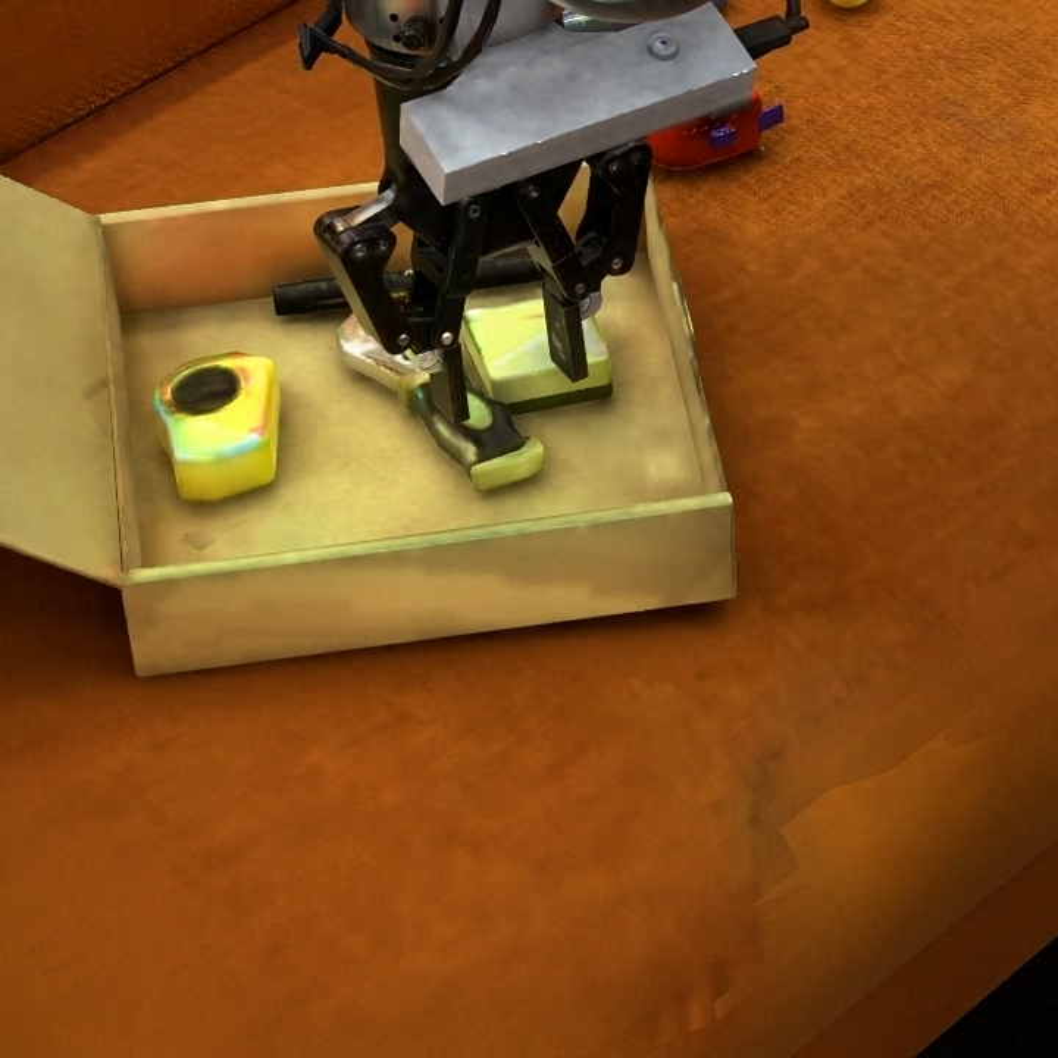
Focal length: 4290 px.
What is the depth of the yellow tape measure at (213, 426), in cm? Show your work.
Physical size: about 5.0 cm
Edges: (159, 436), (278, 416)
Apparent size = sqrt((278 - 159)^2 + (436 - 416)^2) = 121 px
Distance from the camera = focal length * physical size / apparent size = 4290 * 5.0 / 121 = 177.3 cm
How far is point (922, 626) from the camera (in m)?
1.76
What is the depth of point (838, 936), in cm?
173.1
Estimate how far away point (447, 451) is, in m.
1.79
